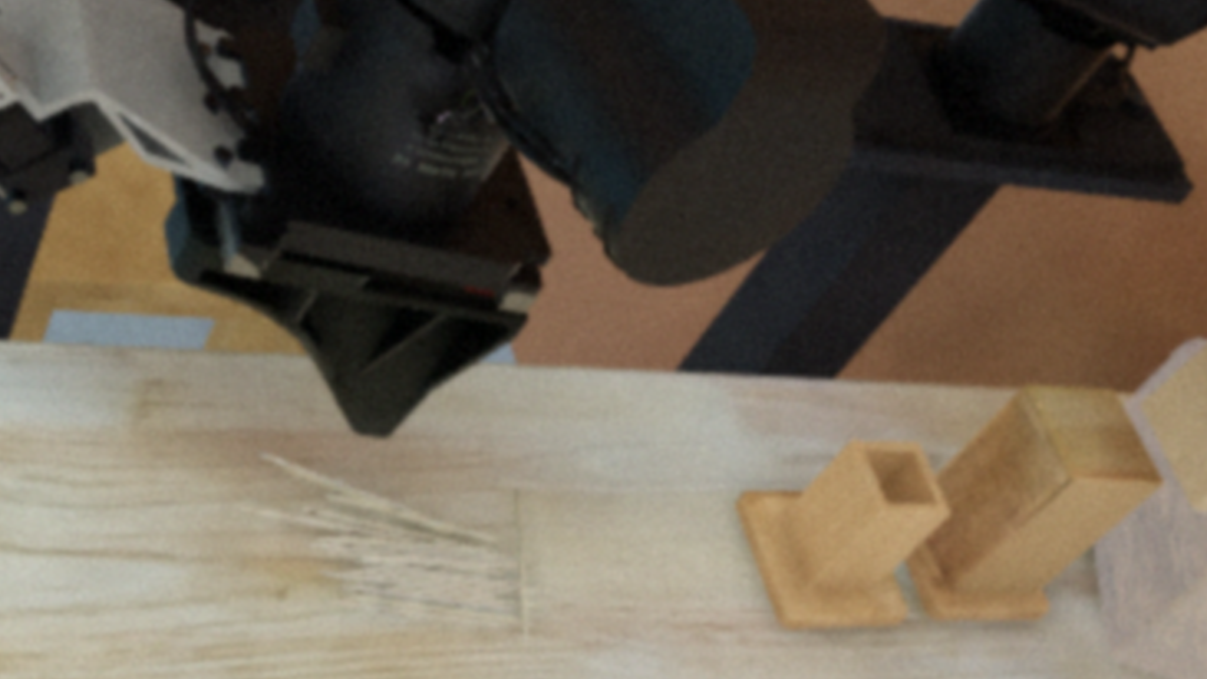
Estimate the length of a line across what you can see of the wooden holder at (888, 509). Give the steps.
Actual size ≈ 7.1 cm
Opposite edges: (761, 574), (945, 505)
Size in pixels = √((945 − 761)² + (574 − 505)²) = 197 px
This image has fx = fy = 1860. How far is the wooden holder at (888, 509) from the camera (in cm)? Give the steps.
Distance = focal length × actual size ÷ size in pixels = 1860 × 7.1 ÷ 197 = 67.0 cm
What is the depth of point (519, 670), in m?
0.62
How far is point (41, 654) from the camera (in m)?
0.56
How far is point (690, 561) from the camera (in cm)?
67.4
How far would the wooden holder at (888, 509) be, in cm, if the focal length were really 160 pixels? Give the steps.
Distance = focal length × actual size ÷ size in pixels = 160 × 7.1 ÷ 197 = 5.8 cm
